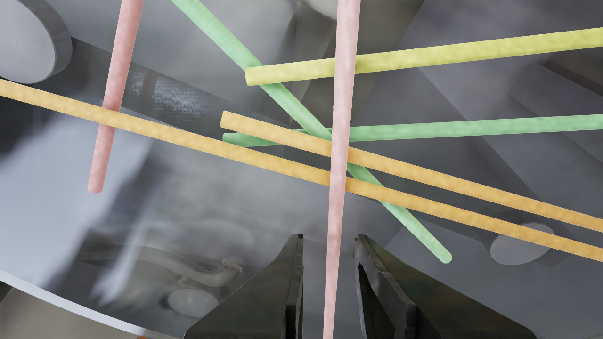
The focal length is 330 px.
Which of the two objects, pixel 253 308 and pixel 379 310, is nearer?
pixel 253 308

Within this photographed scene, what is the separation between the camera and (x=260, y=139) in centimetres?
13.3

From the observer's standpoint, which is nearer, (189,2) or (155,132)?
(189,2)

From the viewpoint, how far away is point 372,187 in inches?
5.30

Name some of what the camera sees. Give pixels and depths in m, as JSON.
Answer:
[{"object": "yellow straw", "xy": [450, 52], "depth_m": 0.106}, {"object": "orange rod", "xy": [506, 197], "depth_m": 0.141}, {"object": "pink straw", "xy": [349, 28], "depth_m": 0.090}, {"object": "green rod", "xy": [198, 13], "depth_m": 0.102}]

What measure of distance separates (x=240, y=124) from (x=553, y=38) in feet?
0.344

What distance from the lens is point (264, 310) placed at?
7.9cm

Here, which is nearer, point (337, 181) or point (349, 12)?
point (349, 12)

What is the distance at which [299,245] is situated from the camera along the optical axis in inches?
4.90

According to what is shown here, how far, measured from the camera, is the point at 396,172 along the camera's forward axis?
5.11 inches

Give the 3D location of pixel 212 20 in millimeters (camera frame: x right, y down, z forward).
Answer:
(-28, -47, 104)

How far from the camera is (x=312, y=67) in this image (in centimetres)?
10.7

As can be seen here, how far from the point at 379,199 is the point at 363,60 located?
5.7cm

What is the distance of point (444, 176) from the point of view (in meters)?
0.134

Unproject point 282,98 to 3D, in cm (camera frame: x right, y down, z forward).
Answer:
(-0.7, -2.5, 11.7)

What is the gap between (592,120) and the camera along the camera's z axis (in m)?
0.128

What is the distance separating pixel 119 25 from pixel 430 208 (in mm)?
133

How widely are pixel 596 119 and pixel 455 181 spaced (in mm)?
57
